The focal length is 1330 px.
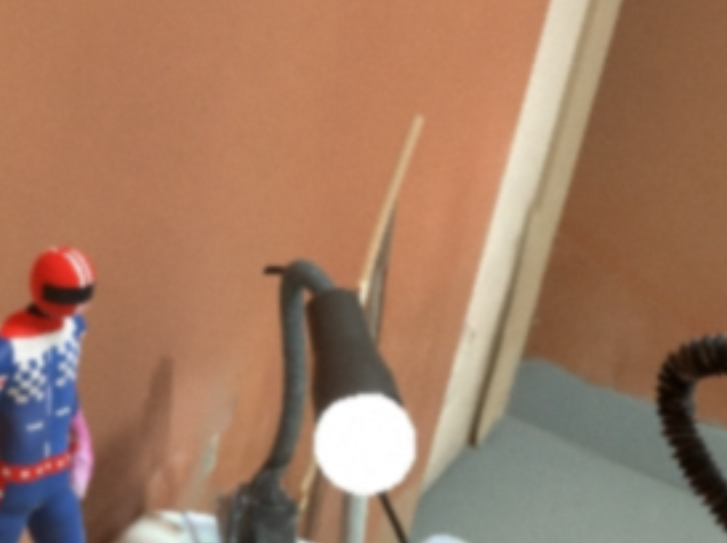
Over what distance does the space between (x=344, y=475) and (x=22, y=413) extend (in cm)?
24.1

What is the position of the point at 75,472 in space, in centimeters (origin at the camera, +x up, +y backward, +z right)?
(-12.2, -78.8, -17.4)

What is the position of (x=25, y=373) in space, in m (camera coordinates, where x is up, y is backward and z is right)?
(-0.054, -0.683, -0.177)

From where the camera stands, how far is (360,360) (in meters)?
0.88

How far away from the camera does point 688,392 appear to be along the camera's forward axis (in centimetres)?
31.9

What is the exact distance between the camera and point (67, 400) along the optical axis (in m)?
0.72

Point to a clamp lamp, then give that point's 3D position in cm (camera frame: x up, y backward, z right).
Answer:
[344,344], at (-5.0, -89.4, -1.3)

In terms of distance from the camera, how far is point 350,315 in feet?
2.99

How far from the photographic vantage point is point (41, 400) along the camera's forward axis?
0.70 meters

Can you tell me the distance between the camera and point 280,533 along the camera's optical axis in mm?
1015

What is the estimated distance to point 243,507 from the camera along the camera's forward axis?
1.04 metres

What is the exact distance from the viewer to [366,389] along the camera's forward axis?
87.0cm
